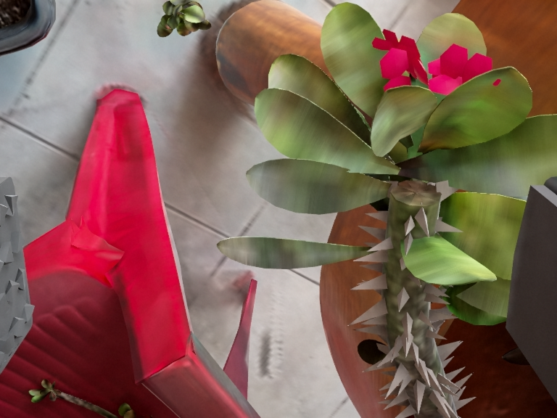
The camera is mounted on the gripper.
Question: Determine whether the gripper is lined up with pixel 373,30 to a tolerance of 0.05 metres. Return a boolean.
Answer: true

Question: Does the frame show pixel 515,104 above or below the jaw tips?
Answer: above

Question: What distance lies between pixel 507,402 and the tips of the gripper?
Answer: approximately 0.217 metres

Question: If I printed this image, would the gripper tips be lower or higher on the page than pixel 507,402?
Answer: higher

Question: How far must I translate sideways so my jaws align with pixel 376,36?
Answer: right by 0.029 metres

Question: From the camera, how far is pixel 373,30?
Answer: approximately 0.167 metres

